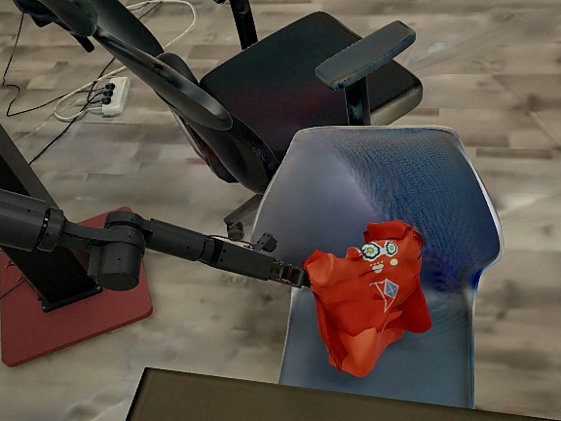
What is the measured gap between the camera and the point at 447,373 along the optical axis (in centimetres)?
126.5

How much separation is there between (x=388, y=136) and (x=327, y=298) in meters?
0.322

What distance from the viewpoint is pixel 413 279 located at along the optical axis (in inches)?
44.88

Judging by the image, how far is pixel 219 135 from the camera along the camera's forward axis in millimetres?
1588

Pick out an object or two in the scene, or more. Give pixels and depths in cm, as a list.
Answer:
- red printed shirt [357, 291]: 108.7 cm
- black office chair [351, 74]: 145.9 cm
- white power strip [113, 105]: 265.2 cm

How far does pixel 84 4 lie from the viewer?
3.890 ft

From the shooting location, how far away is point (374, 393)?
1.258 metres

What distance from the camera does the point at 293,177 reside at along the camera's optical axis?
126.7 centimetres

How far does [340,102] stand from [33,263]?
3.269 ft

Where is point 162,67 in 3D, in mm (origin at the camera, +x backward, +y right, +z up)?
(-1244, -226, 273)

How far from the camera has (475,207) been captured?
1.212m

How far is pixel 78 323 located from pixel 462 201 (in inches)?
50.61

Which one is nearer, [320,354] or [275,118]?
[320,354]

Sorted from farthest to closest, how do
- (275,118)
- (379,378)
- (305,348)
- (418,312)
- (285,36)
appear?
(285,36), (275,118), (305,348), (379,378), (418,312)

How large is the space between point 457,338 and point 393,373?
0.152 meters

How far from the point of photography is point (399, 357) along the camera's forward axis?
1.305m

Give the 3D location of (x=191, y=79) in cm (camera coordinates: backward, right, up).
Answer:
(-188.2, -25.8, 38.0)

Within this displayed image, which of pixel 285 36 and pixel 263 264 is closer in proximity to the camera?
pixel 263 264
